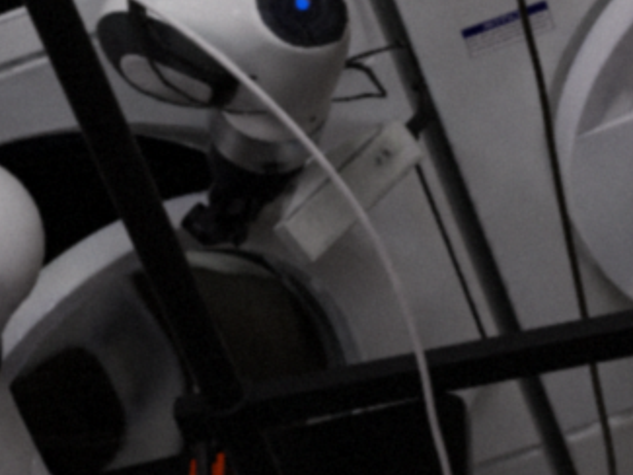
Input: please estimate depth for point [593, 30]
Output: 3.2 m.
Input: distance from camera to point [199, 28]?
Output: 2.7 m.
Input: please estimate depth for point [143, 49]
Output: 2.7 m.
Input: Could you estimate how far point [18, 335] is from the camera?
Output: 3.0 m.
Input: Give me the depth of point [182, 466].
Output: 2.9 m.
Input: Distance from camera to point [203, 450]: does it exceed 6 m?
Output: No.
